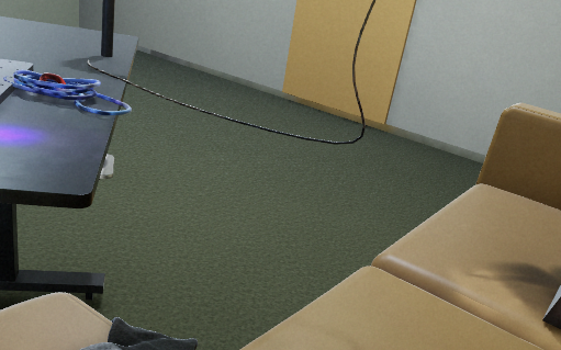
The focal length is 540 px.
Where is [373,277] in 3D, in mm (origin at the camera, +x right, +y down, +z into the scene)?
(184, 205, 1067)

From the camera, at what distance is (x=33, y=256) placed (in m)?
1.743

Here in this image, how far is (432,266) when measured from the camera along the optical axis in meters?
1.131

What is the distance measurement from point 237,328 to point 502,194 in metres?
0.875

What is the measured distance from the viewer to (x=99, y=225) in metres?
2.006

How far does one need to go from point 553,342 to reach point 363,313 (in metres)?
0.365

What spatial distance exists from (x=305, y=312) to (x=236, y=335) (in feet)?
2.289

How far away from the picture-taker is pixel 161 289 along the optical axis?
1694mm

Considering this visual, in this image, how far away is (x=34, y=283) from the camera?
4.879 feet

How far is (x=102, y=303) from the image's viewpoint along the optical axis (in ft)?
5.165

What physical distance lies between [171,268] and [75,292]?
14.46 inches

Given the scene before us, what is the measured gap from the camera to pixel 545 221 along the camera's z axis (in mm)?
1450

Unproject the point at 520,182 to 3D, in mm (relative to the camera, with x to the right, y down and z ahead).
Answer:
(734, 28, 1676)

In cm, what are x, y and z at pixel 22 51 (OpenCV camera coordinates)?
(-50.9, -24.0, 109.1)

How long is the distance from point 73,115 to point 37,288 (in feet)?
2.970

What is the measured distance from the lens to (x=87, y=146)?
67.9 cm

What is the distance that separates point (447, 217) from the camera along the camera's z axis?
138.2cm
